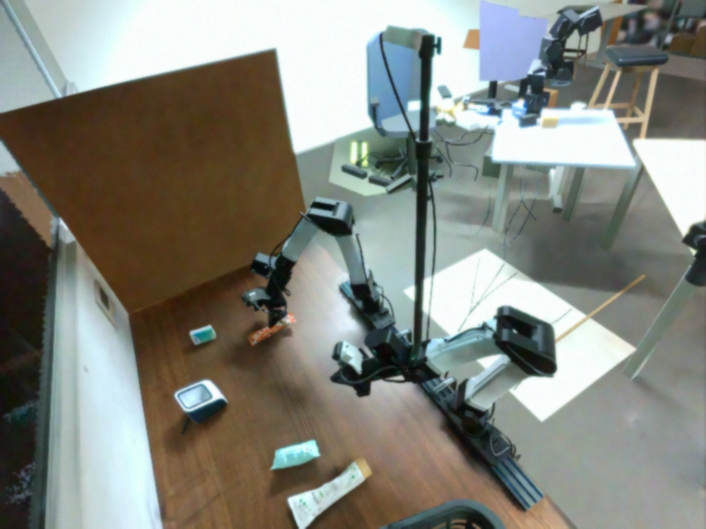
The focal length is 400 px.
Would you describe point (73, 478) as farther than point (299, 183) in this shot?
No

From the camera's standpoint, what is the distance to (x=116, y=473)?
839mm

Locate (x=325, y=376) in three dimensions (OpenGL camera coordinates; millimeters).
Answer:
(-84, -346, -1227)

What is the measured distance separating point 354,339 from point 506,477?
0.58 meters

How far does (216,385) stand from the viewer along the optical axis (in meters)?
1.24

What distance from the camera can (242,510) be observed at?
3.153 feet

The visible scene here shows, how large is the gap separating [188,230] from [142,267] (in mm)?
220

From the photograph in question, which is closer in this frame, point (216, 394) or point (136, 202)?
point (216, 394)

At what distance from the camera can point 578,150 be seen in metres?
2.16

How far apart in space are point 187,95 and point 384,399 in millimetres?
1086

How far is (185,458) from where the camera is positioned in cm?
107.3

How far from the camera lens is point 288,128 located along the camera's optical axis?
4.708 feet

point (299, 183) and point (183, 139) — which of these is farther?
point (299, 183)

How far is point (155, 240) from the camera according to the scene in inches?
56.36

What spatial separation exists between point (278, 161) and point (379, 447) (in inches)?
41.09

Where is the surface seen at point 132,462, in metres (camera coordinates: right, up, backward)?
(-0.528, -0.475, -0.950)

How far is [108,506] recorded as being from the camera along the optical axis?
0.75 m

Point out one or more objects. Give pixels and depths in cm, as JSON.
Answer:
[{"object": "white conditioner tube", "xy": [310, 506], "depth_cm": 92.4}, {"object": "mint green packet", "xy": [292, 455], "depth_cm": 99.3}, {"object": "barcode scanner", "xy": [208, 396], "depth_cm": 115.0}]
